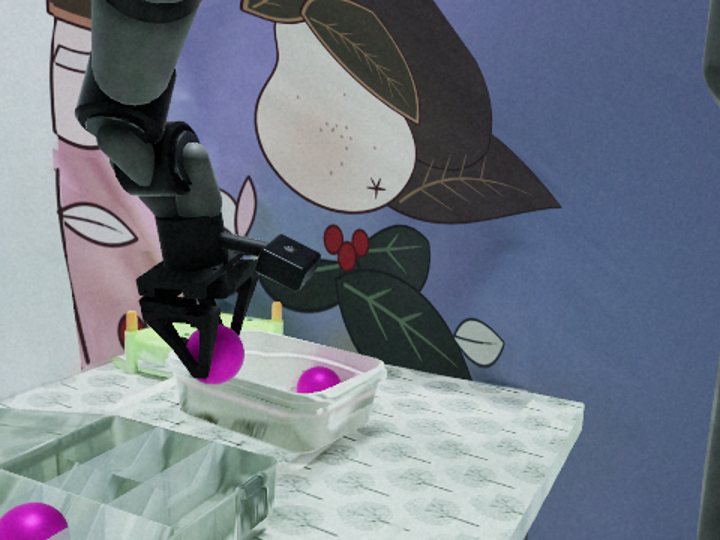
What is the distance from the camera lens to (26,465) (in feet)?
2.108

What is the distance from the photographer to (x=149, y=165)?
0.560 m

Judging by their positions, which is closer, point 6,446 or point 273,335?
point 6,446

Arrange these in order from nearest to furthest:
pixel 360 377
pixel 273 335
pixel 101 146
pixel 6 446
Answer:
1. pixel 101 146
2. pixel 6 446
3. pixel 360 377
4. pixel 273 335

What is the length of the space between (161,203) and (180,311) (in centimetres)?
9.1

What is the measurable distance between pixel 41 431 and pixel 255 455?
0.812 ft

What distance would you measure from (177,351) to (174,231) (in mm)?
110

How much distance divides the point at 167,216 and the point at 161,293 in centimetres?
6.6

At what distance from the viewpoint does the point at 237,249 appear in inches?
24.86

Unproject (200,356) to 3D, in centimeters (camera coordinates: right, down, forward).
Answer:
(-13.9, 7.5, 65.0)

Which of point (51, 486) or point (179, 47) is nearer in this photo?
point (179, 47)

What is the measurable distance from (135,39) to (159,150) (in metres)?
0.142

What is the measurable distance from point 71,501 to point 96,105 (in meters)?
0.300

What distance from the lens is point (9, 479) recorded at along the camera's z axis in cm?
59.9

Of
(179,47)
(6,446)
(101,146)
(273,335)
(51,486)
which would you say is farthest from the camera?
(273,335)

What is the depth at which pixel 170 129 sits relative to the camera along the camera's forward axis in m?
0.568

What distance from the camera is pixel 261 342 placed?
968mm

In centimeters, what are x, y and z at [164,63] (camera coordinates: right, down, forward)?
(-12.2, -12.8, 46.6)

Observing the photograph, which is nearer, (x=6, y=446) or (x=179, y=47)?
(x=179, y=47)

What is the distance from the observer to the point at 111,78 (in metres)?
0.481

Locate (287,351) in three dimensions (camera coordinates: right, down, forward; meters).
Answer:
(-0.092, 0.103, 0.948)

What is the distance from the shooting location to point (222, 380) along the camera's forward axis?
2.217 ft

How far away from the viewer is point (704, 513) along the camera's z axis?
46.7 centimetres
